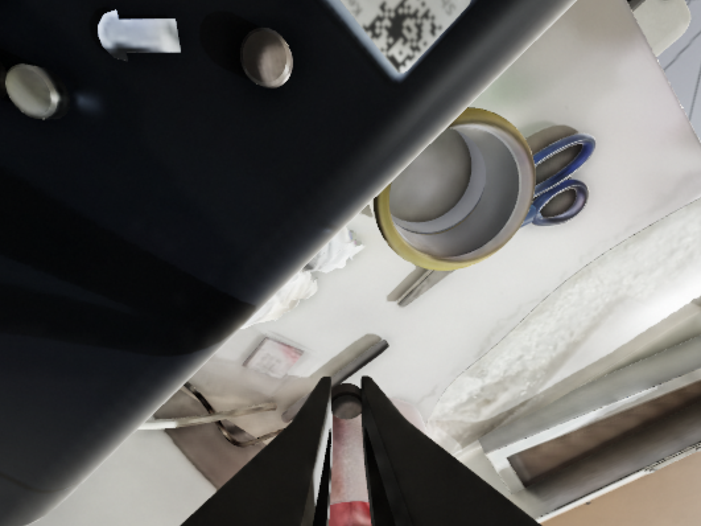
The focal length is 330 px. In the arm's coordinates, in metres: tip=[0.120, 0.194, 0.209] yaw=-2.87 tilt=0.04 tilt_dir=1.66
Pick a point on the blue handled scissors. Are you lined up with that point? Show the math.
Blue handled scissors: pixel (581, 200)
Spot straight below the gripper: (342, 248)
Error right in the image ≈ 0.184 m
Error up in the image ≈ 0.029 m
Image right, in the arm's axes = (cos(yaw), sin(yaw)) = (cos(-2.87), sin(-2.87)) = (-0.963, -0.268)
Image up, in the arm's axes = (-sin(yaw), cos(yaw)) = (0.268, -0.963)
Move = error right × image right + error up × image up = 0.184 × (-0.963, -0.268) + 0.029 × (0.268, -0.963) = (-0.169, -0.077) m
Target = tip + move = (0.120, 0.194) + (-0.169, -0.077) = (-0.049, 0.117) m
Distance to move = √((-0.169)² + (-0.077)²) = 0.186 m
Lined up (within 0.02 m)? 0.186 ≥ 0.02, so no
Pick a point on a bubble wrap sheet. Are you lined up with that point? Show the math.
Bubble wrap sheet: pixel (687, 283)
Spot straight below the gripper: (342, 248)
Error right in the image ≈ 0.301 m
Error up in the image ≈ -0.046 m
Image right, in the arm's axes = (cos(yaw), sin(yaw)) = (cos(-2.87), sin(-2.87)) = (-0.963, -0.268)
Image up, in the arm's axes = (-sin(yaw), cos(yaw)) = (0.268, -0.963)
Move = error right × image right + error up × image up = 0.301 × (-0.963, -0.268) + (-0.046) × (0.268, -0.963) = (-0.302, -0.036) m
Target = tip + move = (0.120, 0.194) + (-0.302, -0.036) = (-0.182, 0.158) m
Distance to move = √((-0.302)² + (-0.036)²) = 0.304 m
Lined up (within 0.02 m)? 0.304 ≥ 0.02, so no
